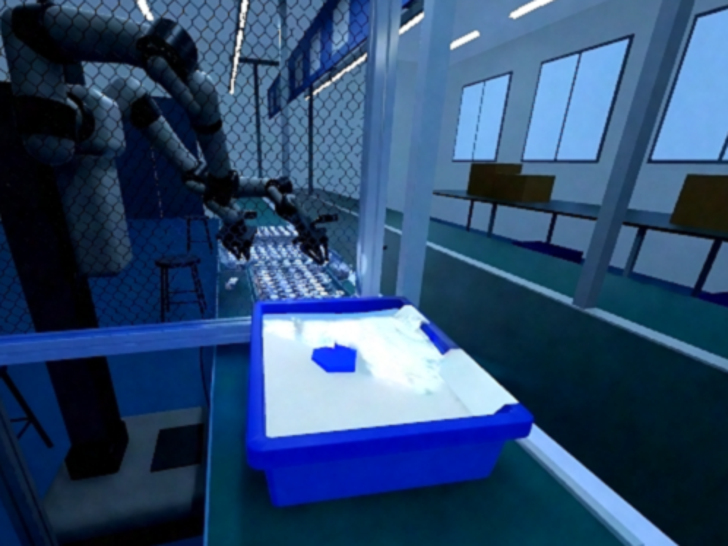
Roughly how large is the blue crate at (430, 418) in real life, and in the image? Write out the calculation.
Real size: about 30.9 cm
Opposite edges: (247, 404), (511, 394)
Size in the image = sqrt((511 - 247)^2 + (404 - 394)^2) = 264 px
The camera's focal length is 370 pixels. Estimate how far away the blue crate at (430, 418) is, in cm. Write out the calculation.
Distance from the camera = focal length * real size / size in the image = 370 * 30.9 / 264 = 43.3 cm
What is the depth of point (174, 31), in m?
0.624
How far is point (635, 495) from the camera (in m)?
0.441
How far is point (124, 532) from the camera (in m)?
1.036
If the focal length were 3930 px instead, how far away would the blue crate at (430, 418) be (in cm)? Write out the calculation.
Distance from the camera = focal length * real size / size in the image = 3930 * 30.9 / 264 = 460.0 cm
